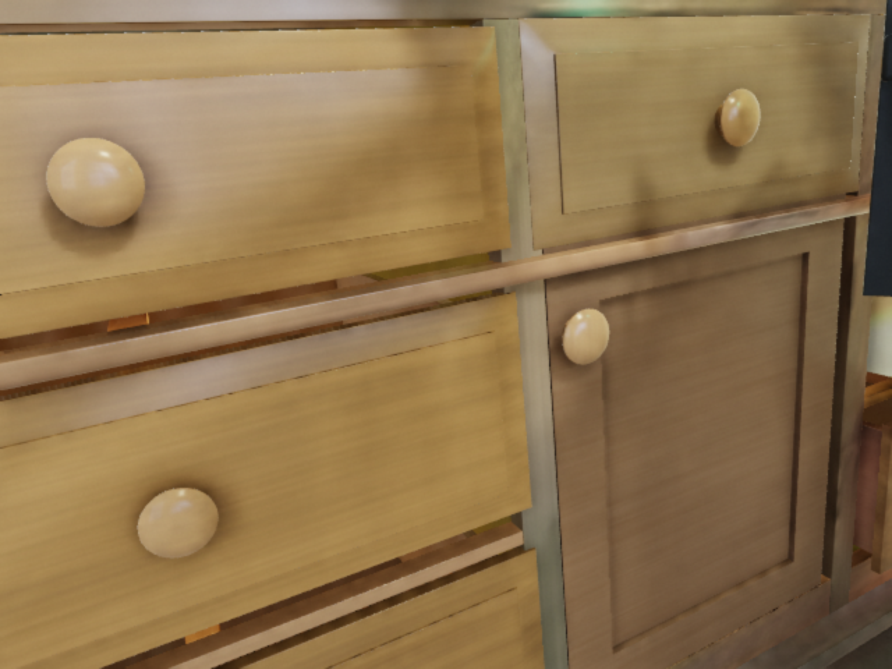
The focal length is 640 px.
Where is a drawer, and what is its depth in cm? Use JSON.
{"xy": [737, 113], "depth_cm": 52.4}
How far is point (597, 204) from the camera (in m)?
0.507
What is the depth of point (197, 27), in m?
0.380
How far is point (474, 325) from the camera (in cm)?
48.2
